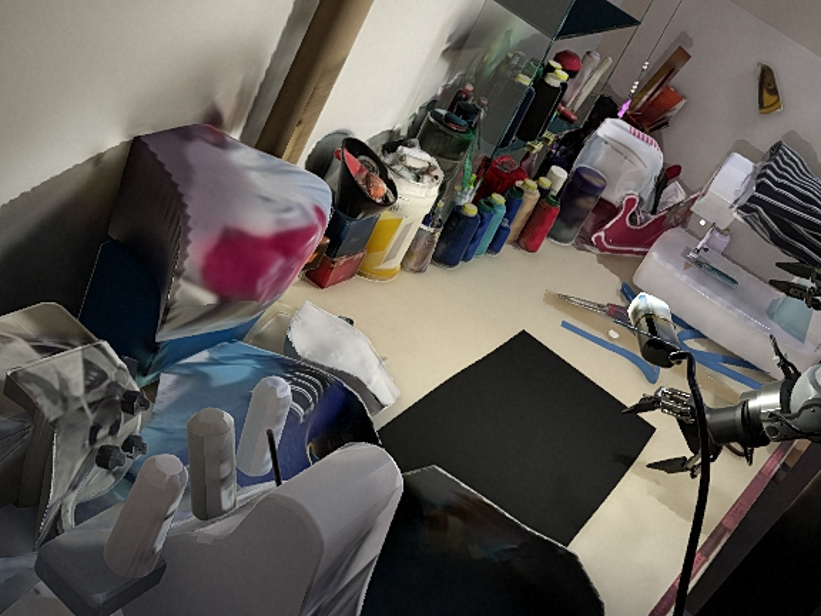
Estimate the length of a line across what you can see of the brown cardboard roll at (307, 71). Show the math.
Real span: about 5.7 cm
Endpoints: (292, 64), (334, 83)
Apparent span = sqrt((334 - 292)^2 + (83 - 64)^2) = 46 px
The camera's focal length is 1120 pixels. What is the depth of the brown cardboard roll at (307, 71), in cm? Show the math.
Distance = focal length * real span / apparent span = 1120 * 5.7 / 46 = 138.8 cm
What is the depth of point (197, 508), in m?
1.01
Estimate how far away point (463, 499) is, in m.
1.41
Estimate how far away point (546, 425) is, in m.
1.66
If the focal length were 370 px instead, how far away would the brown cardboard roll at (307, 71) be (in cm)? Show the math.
Distance = focal length * real span / apparent span = 370 * 5.7 / 46 = 45.8 cm
